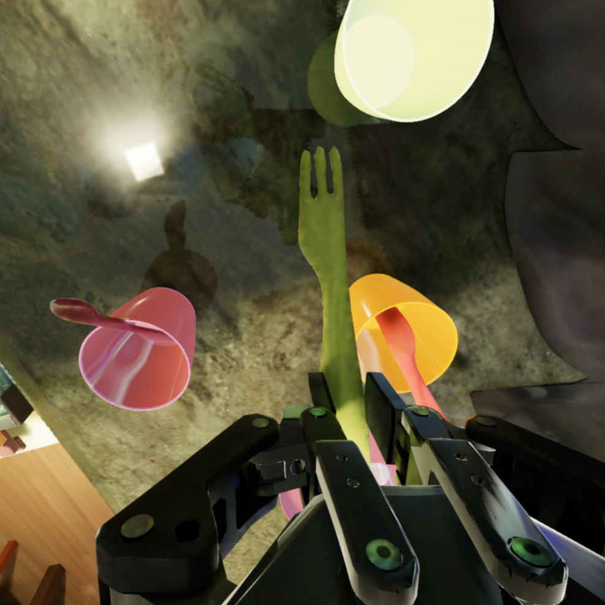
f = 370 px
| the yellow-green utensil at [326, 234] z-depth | 7.1 in. |
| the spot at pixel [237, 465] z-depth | 3.8 in. |
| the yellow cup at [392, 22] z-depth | 10.2 in. |
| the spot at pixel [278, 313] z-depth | 13.4 in. |
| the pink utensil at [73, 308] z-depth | 7.3 in. |
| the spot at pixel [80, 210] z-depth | 11.3 in. |
